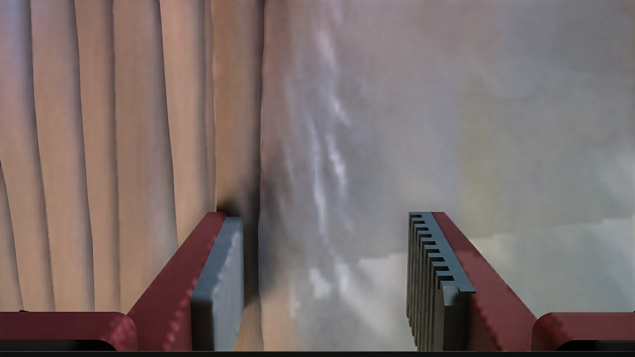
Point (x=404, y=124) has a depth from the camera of 151 mm.
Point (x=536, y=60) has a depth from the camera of 173 mm.
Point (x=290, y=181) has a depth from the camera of 135 mm.
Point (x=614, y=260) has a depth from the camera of 194 mm.
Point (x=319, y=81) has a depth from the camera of 136 mm.
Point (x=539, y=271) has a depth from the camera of 181 mm.
